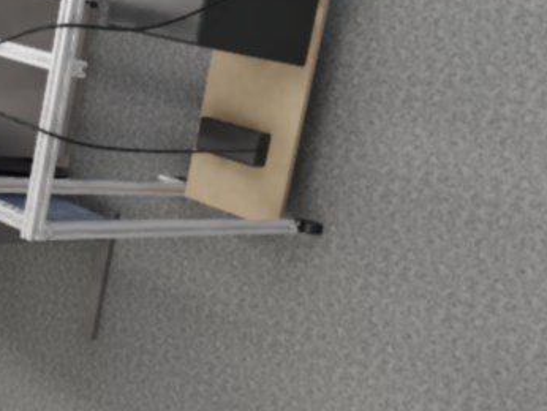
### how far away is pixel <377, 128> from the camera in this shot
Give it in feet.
5.1 ft

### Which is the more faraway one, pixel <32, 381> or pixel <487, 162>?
Pixel <32, 381>

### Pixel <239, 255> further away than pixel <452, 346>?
Yes

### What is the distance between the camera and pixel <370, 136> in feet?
5.2 ft

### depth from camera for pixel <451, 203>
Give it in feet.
4.9 ft

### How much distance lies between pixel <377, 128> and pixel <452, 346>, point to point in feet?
1.2 ft

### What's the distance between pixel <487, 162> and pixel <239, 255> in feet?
1.7 ft

